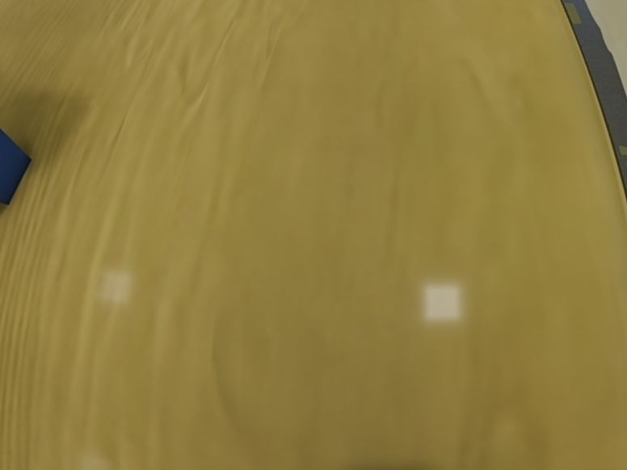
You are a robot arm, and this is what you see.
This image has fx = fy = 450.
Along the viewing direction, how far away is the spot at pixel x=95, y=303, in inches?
About 7.7 in
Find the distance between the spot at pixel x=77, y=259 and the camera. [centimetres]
About 20.8 cm
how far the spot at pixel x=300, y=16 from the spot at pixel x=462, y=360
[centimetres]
About 21.8 cm
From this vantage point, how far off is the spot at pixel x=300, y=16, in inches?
About 10.1 in
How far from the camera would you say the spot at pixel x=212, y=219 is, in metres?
About 0.205 m
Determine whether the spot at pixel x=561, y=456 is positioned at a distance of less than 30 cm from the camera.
Yep
